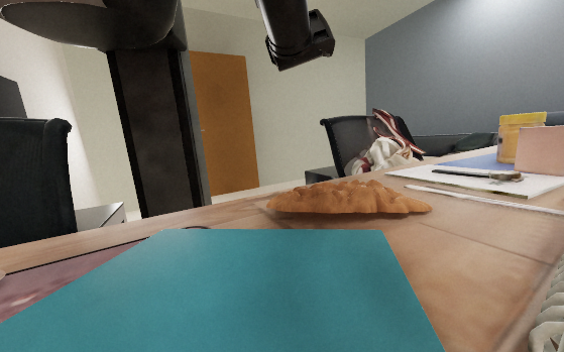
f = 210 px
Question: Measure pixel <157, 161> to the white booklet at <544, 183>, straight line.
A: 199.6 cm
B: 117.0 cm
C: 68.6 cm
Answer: C

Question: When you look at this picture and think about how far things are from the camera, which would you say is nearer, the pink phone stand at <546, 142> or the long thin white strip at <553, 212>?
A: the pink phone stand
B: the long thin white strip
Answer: B

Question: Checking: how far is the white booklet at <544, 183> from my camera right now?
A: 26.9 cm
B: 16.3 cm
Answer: A

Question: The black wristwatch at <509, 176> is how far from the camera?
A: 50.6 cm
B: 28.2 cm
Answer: B

